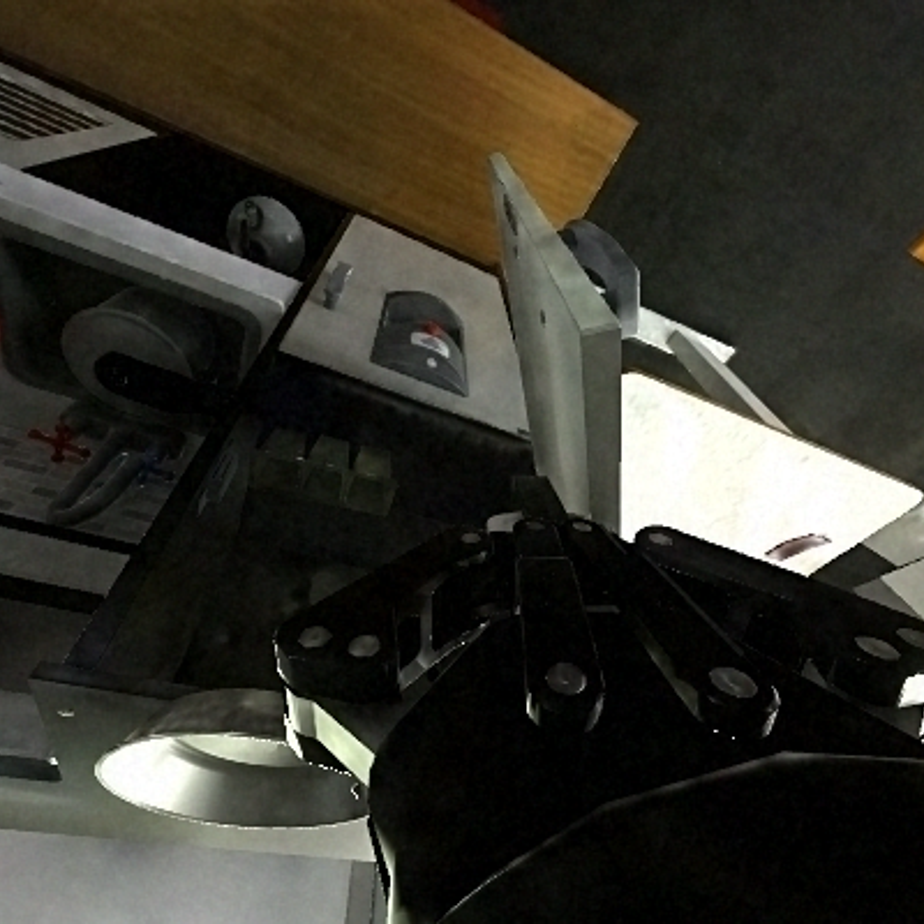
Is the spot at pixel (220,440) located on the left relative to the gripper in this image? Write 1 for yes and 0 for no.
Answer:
1
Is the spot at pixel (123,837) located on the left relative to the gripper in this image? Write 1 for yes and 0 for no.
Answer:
1
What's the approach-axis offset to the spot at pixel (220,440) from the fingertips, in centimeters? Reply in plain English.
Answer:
The fingertips would come level with the spot at pixel (220,440) after a forward move of 14.6 centimeters.
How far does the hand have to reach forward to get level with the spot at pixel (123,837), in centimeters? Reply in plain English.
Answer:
For the fingertips to be even with the spot at pixel (123,837), the arm must advance 8.6 centimeters.
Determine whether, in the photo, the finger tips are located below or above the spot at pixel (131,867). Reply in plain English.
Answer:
In the photo, the finger tips are above the spot at pixel (131,867).
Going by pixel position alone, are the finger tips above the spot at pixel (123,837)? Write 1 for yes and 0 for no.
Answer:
1.
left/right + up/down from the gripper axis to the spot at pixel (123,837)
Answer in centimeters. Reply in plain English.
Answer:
The alignment correction needed for the spot at pixel (123,837) in gripper coordinates is 28.0 centimeters to the left and 32.9 centimeters down.
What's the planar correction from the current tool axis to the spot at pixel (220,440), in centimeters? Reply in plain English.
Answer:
In the end effector's frame, pointing the fingers straight at the spot at pixel (220,440) calls for a shift of 18.2 centimeters to the left and 2.2 centimeters down.
